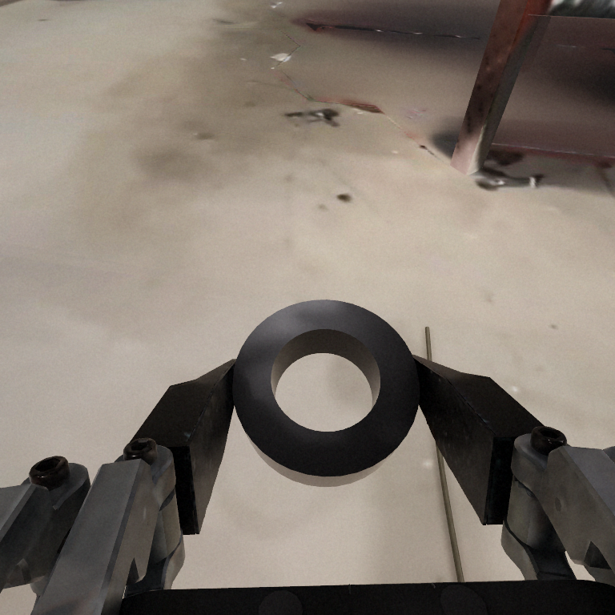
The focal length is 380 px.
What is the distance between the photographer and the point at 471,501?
0.271ft

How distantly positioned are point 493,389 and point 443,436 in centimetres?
1.8

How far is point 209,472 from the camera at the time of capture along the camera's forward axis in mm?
86

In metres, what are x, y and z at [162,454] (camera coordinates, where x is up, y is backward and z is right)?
(-0.026, -0.067, -0.025)

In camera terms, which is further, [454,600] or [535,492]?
[535,492]

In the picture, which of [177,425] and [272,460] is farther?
[272,460]

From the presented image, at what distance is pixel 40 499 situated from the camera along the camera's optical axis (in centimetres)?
5.1

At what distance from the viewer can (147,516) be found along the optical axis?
54 mm

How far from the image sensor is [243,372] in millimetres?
119

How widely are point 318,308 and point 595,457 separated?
9.0 centimetres

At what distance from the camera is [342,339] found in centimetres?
13.2

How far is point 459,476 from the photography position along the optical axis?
0.09 m

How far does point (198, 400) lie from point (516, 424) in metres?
0.07

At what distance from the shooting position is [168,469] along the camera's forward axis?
6.5 centimetres

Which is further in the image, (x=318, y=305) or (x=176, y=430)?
(x=318, y=305)

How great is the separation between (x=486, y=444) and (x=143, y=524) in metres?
0.06

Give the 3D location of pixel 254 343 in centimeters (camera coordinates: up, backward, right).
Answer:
(-1.2, -12.5, -1.7)

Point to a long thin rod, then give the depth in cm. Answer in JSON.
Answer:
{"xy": [456, 550], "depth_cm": 35.2}
